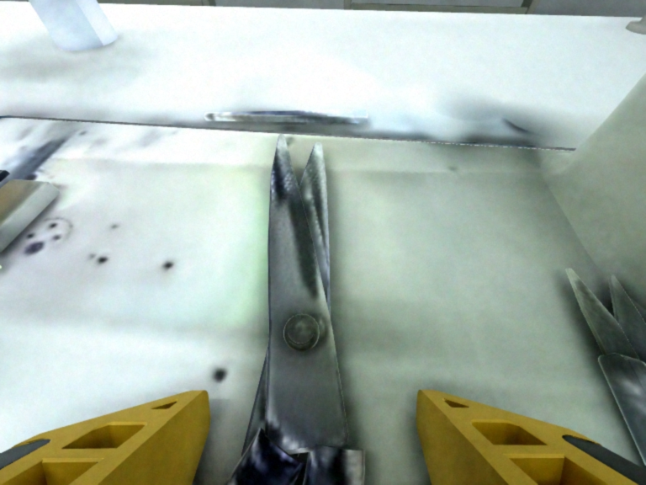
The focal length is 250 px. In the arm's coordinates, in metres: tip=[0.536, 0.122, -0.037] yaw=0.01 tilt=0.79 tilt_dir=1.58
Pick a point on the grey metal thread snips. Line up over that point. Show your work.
Grey metal thread snips: pixel (616, 343)
Where the gripper would land: (313, 401)
Offset right in the picture ≈ 0.109 m
Offset up in the picture ≈ 0.018 m
Picture right, in the arm's axes = (cos(yaw), sin(yaw)) = (cos(0.01), sin(0.01)) = (1.000, 0.010)
Picture up, in the arm's axes = (-sin(yaw), cos(yaw)) = (-0.010, 1.000)
Move = offset right × picture right + offset up × picture up = 0.109 × (1.000, 0.010) + 0.018 × (-0.010, 1.000) = (0.109, 0.019) m
New position = tip + move = (0.536, 0.122) + (0.109, 0.019) = (0.645, 0.141) m
Distance to move = √(0.109² + 0.019²) = 0.111 m
Lined up to begin with (within 0.02 m)? 0.111 ≥ 0.02, so no
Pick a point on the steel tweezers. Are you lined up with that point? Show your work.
Steel tweezers: pixel (214, 116)
Where the gripper would land: (313, 401)
Offset right in the picture ≈ -0.075 m
Offset up in the picture ≈ 0.172 m
Picture right, in the arm's axes = (cos(yaw), sin(yaw)) = (cos(0.01), sin(0.01)) = (1.000, 0.010)
Picture up, in the arm's axes = (-sin(yaw), cos(yaw)) = (-0.010, 1.000)
Move = offset right × picture right + offset up × picture up = -0.075 × (1.000, 0.010) + 0.172 × (-0.010, 1.000) = (-0.077, 0.171) m
New position = tip + move = (0.536, 0.122) + (-0.077, 0.171) = (0.459, 0.293) m
Distance to move = √((-0.077)² + 0.171²) = 0.188 m
Lined up (within 0.02 m)? 0.188 ≥ 0.02, so no
